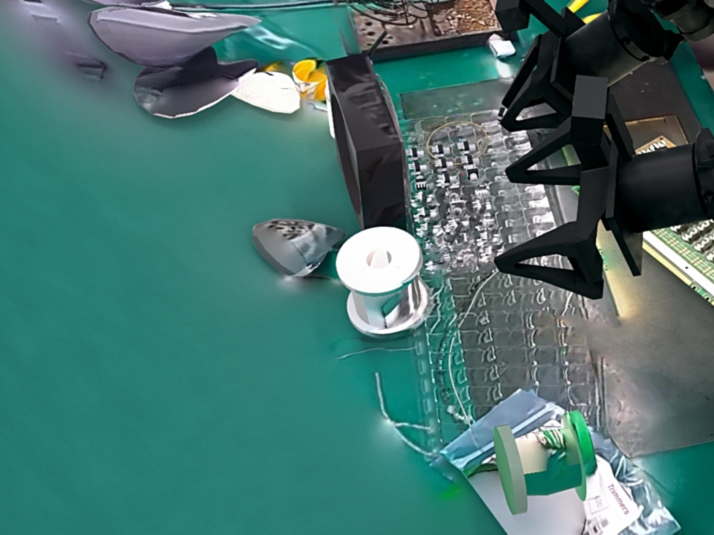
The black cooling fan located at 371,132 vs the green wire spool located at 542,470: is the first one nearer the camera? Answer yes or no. no
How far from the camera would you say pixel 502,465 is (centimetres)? 96.0
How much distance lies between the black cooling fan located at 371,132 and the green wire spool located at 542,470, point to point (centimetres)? 32.1
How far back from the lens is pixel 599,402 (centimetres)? 102.7
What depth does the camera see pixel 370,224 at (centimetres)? 114.0
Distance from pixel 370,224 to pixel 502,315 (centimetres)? 14.3
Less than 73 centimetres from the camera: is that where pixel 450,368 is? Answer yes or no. no
